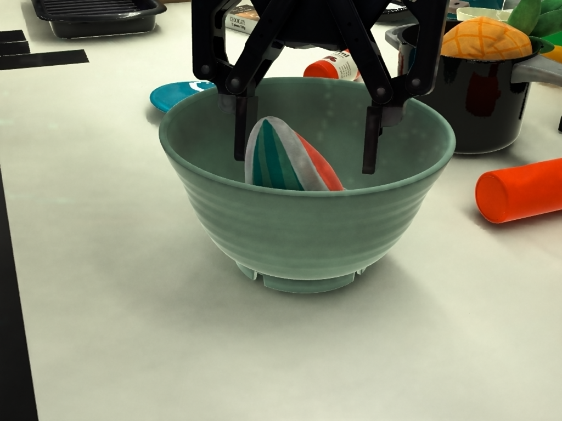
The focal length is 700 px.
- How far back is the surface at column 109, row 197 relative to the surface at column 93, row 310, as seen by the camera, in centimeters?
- 11.3 cm
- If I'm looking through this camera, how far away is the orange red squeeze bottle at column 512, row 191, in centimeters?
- 46.3 cm
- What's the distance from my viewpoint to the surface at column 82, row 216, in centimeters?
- 48.0 cm
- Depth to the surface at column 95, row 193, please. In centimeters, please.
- 50.8 cm
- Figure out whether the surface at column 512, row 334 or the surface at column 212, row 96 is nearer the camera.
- The surface at column 512, row 334
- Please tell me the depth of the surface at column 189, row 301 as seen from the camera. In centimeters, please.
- 40.0 cm
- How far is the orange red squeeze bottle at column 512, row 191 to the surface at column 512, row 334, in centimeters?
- 11.8 cm
